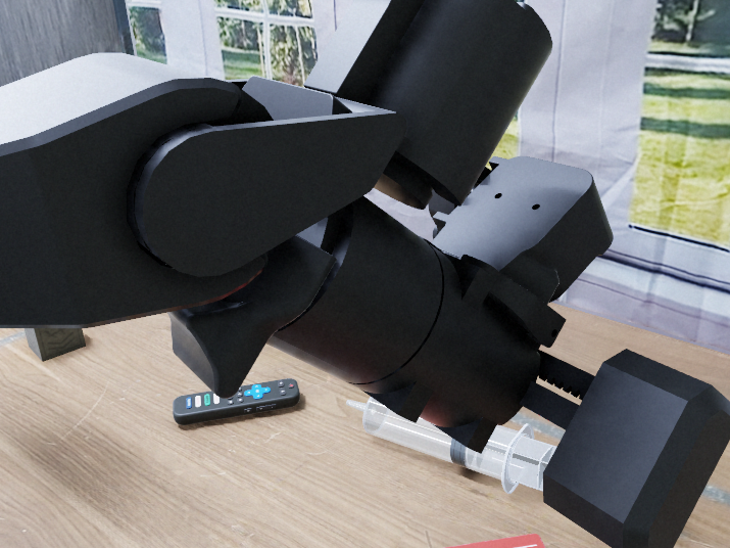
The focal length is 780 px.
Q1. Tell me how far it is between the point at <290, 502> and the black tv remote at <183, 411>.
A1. 0.178 metres

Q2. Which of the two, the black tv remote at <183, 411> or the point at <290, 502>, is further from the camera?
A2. the black tv remote at <183, 411>

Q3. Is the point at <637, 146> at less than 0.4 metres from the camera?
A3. no

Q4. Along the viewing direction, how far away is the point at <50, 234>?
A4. 0.171 metres

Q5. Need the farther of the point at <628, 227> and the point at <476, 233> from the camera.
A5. the point at <628, 227>

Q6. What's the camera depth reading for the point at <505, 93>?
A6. 0.240 metres

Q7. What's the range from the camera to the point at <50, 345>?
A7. 0.975 metres

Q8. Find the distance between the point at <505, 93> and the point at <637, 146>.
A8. 0.707 metres

